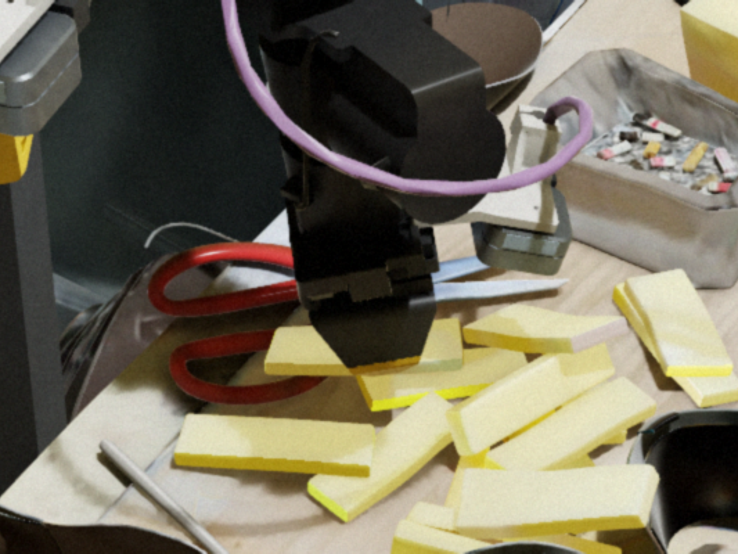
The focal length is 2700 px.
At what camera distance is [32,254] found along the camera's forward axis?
168.8 centimetres

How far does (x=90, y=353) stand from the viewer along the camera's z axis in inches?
80.95

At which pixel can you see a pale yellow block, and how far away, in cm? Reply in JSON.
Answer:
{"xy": [393, 452], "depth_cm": 130.0}

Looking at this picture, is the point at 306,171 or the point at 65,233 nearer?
the point at 306,171

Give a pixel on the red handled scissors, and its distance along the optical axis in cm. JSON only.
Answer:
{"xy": [182, 258], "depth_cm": 141.9}

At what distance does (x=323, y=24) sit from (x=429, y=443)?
237 millimetres

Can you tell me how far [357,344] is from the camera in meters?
1.28

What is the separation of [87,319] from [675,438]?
101.6cm

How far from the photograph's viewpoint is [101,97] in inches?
84.60

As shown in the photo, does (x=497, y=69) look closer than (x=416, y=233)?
No

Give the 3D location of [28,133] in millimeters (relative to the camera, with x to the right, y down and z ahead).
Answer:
(-111, -47, 879)

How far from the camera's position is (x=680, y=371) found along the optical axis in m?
1.34

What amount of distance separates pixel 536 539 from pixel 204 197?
94.4 cm

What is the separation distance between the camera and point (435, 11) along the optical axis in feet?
5.29

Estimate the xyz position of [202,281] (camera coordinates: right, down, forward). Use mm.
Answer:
(-130, 4, 2103)

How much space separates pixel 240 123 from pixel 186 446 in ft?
2.58

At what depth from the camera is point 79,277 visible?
230.3 cm

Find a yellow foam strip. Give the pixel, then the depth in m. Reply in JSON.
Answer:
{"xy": [500, 330], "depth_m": 1.351}

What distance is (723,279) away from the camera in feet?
4.62

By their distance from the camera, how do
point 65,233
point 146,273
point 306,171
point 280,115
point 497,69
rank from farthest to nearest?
point 65,233, point 146,273, point 497,69, point 306,171, point 280,115
